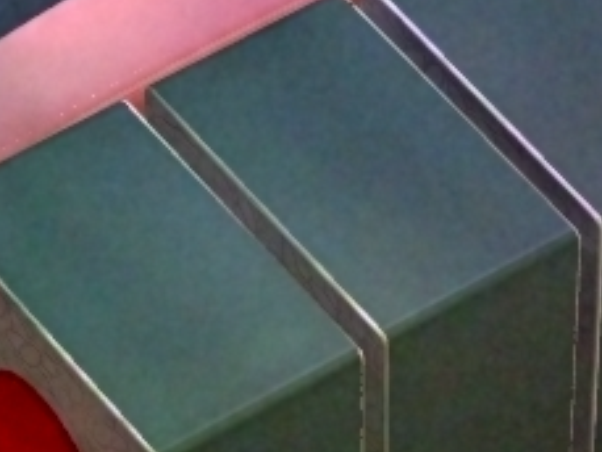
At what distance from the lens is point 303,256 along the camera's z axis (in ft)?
1.548

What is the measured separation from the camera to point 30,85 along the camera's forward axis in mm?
520

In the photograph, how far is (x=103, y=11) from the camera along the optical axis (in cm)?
52.7

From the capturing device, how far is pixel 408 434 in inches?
18.77

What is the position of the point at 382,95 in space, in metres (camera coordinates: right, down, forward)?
(0.007, -0.011, 0.484)

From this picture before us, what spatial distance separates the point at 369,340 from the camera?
0.468 m

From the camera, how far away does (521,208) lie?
1.558 ft

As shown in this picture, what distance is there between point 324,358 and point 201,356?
1.0 centimetres

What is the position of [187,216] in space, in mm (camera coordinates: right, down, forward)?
(-10, -1, 475)

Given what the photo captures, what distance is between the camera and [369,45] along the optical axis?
0.488 metres

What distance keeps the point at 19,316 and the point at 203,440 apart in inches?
0.85

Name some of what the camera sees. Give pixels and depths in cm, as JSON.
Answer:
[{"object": "green block", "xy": [51, 303], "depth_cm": 46.8}]

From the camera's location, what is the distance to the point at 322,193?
47.6 cm
